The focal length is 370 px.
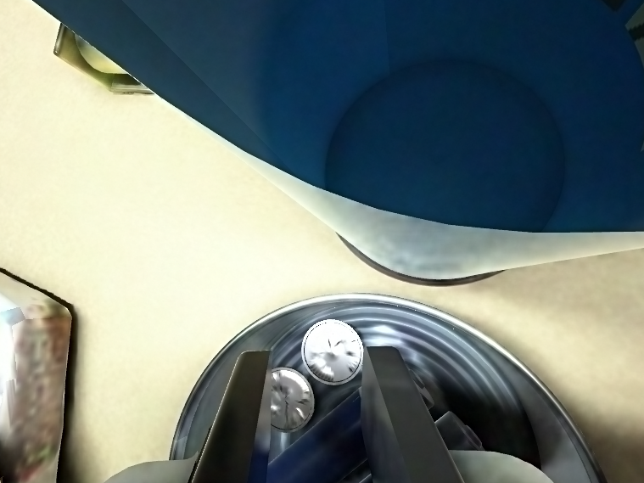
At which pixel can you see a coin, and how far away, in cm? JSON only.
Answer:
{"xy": [327, 348], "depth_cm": 10.8}

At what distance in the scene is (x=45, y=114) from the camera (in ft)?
0.491

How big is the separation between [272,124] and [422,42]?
6.1cm

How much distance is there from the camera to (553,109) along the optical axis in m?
0.103

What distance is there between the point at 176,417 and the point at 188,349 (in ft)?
0.072

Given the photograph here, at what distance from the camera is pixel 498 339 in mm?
104

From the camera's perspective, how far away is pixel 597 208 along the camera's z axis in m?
0.072

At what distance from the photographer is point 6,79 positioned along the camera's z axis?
157 millimetres

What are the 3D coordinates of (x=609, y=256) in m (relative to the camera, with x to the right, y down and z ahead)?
(0.073, 0.004, 0.100)

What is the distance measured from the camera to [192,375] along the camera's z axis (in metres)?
0.122

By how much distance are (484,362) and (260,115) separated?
0.280 feet

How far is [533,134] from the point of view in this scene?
107 millimetres

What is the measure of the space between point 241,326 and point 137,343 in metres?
0.040

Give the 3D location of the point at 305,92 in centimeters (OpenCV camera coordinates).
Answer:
(-0.4, -3.6, 8.9)

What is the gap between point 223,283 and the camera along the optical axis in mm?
123

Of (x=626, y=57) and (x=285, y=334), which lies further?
(x=285, y=334)

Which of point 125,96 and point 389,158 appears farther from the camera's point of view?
point 125,96

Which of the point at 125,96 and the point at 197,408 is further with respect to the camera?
the point at 125,96
